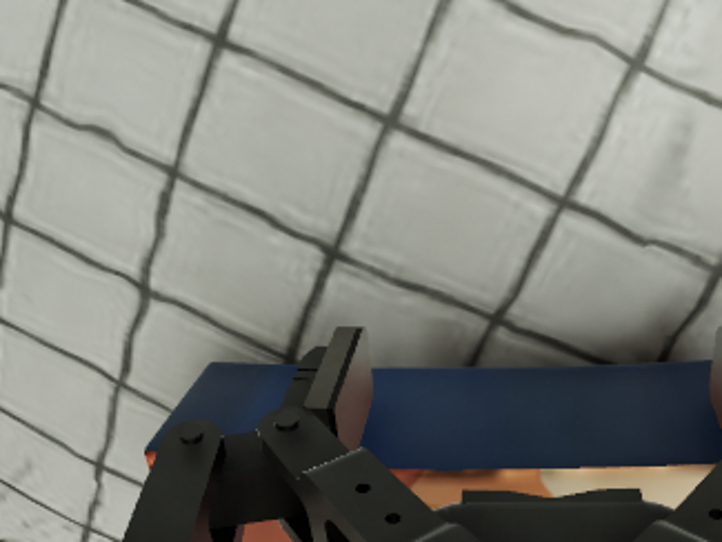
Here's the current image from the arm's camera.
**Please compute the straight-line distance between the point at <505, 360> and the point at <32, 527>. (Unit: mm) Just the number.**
204

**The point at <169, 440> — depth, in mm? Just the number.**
148

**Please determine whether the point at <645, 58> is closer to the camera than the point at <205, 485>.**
no

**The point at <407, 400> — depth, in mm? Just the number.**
199

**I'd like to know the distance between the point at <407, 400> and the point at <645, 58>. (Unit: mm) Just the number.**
104

